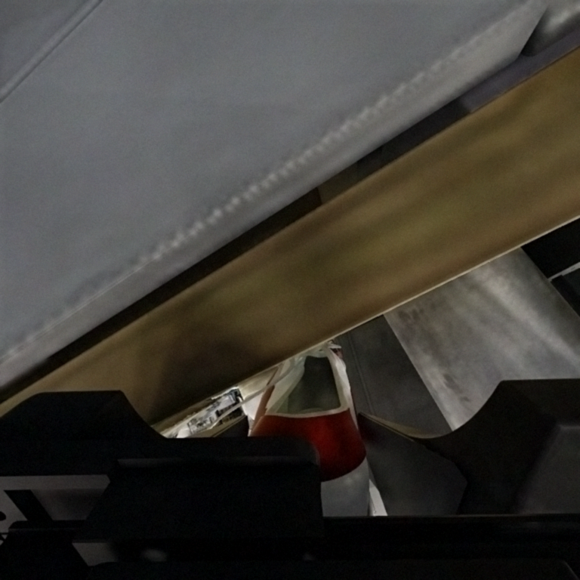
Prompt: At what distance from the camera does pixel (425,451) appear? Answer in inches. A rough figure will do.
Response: Roughly 3 inches from the viewpoint.

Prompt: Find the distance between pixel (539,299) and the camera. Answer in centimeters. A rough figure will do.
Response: About 13 centimeters.

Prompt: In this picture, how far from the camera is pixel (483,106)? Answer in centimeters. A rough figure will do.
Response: Approximately 6 centimeters.

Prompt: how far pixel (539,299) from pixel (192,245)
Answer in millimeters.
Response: It comes to 180 millimeters.

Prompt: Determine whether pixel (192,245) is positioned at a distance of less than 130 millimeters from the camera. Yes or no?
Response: Yes.

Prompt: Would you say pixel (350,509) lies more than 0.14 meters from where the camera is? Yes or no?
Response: No.

